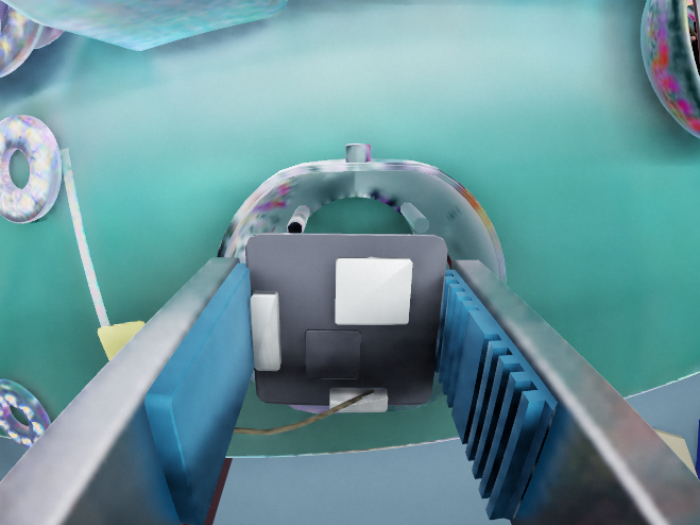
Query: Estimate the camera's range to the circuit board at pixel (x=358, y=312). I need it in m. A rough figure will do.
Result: Approximately 0.08 m.
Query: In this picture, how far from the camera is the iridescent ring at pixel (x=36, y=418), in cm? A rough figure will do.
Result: Close to 15 cm.
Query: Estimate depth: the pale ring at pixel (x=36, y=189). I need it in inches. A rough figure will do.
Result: It's 5 in away.
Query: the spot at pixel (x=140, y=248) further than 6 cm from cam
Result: Yes.
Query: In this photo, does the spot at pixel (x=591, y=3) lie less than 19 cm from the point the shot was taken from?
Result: Yes.
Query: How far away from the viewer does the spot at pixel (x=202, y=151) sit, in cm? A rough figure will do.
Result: 12 cm.
